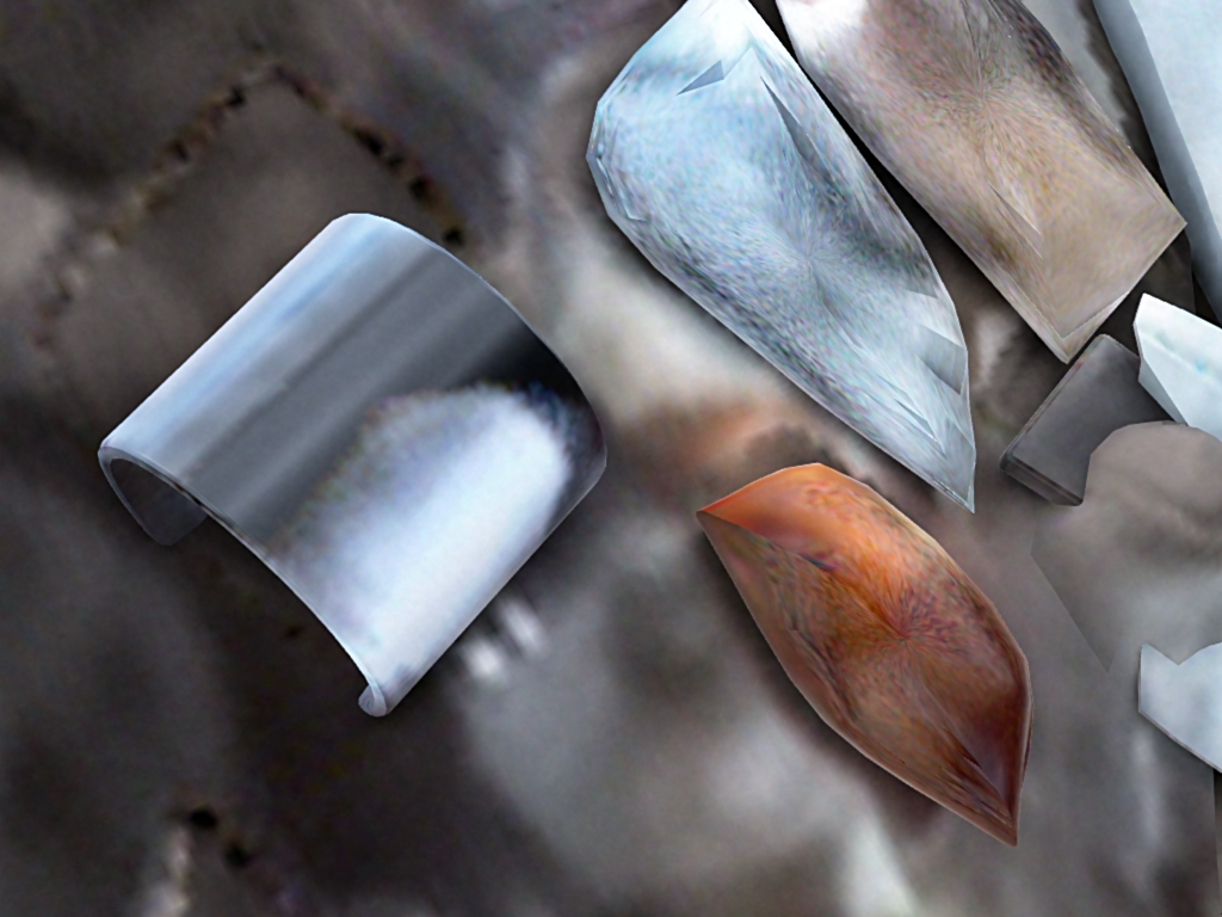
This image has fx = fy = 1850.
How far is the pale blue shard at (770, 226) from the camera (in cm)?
28.3
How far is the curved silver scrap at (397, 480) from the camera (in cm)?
23.2
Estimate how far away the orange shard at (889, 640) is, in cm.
24.9
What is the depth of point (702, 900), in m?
0.241
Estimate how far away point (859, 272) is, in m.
0.277
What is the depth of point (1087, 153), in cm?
29.0
